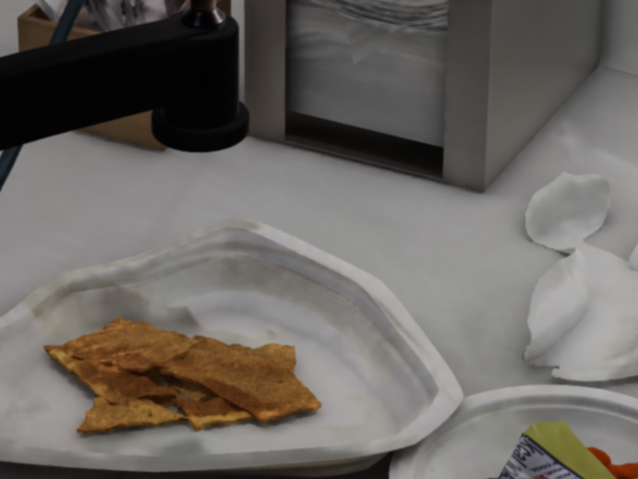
Comparing how far the spot at (494, 174) and the spot at (347, 443) are from the camera, the farther is the spot at (494, 174).
By my estimate, the corn chip at (271, 382) is 1.29 m from the camera.
The range from the camera to the spot at (344, 229) is 1.43 m.
By my estimate, the spot at (499, 378) is 1.31 m from the camera.
The distance between the lens and the spot at (258, 374) is 1.29 m.
The camera is separated from the spot at (30, 228) by 1.43 m.
By my estimate, the spot at (614, 338) is 1.34 m from the camera.
